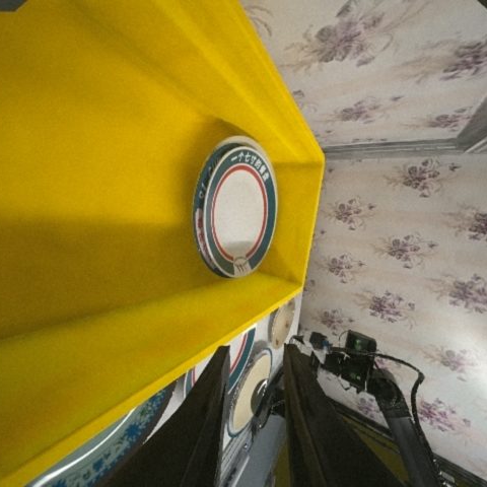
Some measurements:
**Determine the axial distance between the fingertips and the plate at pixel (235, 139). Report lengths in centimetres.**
20.9 cm

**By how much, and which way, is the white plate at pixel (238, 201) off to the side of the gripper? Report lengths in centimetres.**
Left by 3.1 cm

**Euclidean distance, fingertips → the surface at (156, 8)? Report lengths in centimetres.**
21.2 cm

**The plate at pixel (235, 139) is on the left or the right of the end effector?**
Left

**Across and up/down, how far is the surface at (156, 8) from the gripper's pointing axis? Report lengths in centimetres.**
Left by 6.3 cm, up by 17.3 cm

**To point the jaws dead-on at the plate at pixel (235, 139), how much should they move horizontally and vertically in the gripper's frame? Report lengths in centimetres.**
Left by 3.0 cm, up by 10.9 cm

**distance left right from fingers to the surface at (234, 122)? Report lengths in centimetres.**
Left by 3.2 cm

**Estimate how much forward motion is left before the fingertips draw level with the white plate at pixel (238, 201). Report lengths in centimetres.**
21.9 cm

